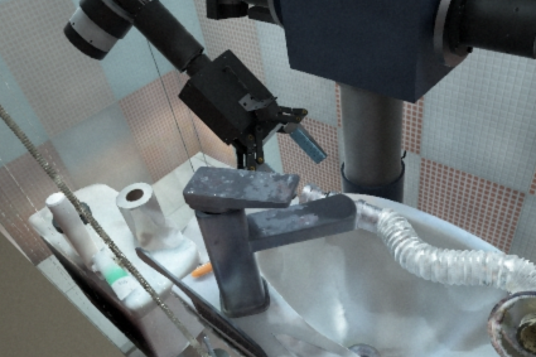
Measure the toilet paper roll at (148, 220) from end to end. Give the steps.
Real size ~ 18.2 cm
Edges: (126, 186), (166, 248)
Size in pixels = sqrt((166 - 126)**2 + (248 - 186)**2) = 74 px
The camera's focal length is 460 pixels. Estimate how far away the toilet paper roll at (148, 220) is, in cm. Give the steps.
Distance from the camera = focal length * real size / size in pixels = 460 * 18.2 / 74 = 113.1 cm
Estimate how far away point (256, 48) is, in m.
1.899
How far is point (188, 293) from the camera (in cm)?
56.5
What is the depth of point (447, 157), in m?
1.575
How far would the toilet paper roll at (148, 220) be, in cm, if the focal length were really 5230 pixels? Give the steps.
Distance from the camera = focal length * real size / size in pixels = 5230 * 18.2 / 74 = 1286.3 cm
